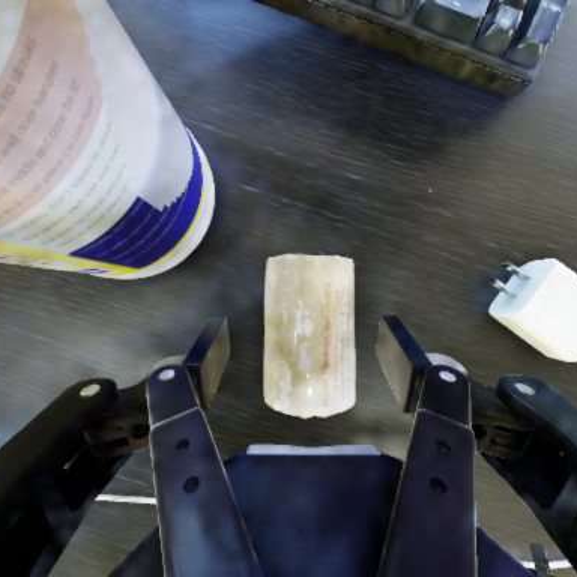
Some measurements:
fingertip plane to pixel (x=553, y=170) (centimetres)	7.2
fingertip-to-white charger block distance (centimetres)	13.7
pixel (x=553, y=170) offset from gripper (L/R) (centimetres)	16.7 right
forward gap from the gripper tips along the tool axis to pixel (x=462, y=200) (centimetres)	6.4
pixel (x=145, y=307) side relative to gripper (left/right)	left
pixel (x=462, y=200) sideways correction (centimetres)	10.6 right
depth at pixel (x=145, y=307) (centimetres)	16.9
